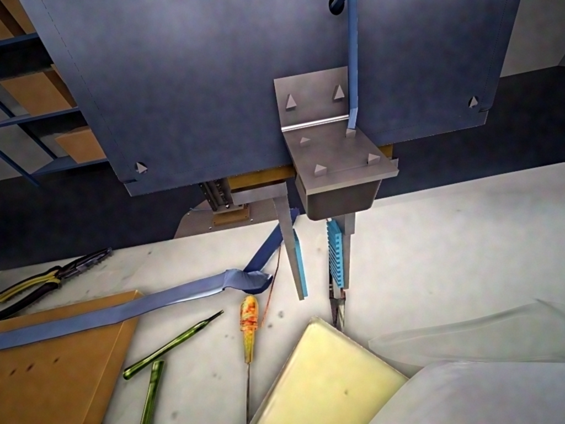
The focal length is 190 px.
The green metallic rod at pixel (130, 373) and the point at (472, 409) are 0.270 m apart.
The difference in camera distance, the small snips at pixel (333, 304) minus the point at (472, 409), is 0.091 m.
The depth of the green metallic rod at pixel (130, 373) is 0.185 m.
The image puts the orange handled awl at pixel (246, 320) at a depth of 0.195 m.
